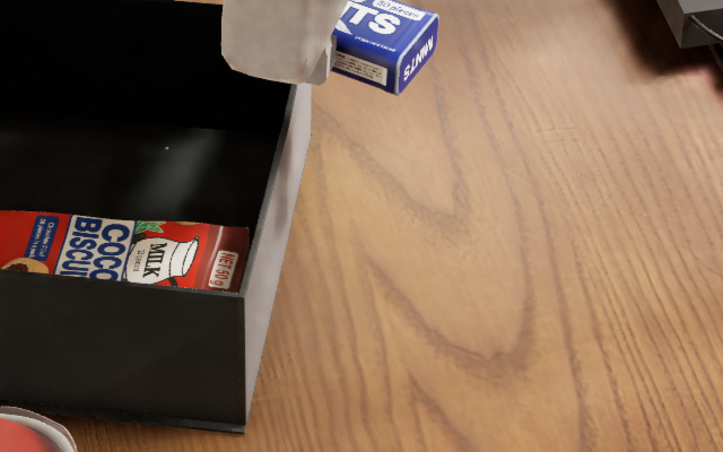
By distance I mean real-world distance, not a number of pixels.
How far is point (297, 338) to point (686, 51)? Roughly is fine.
1 ft
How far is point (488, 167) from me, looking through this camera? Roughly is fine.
4 ft
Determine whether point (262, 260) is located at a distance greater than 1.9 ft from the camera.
yes
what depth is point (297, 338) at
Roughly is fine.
4 ft
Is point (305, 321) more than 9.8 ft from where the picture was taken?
no
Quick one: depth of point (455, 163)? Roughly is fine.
4 ft
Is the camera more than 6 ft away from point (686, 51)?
no
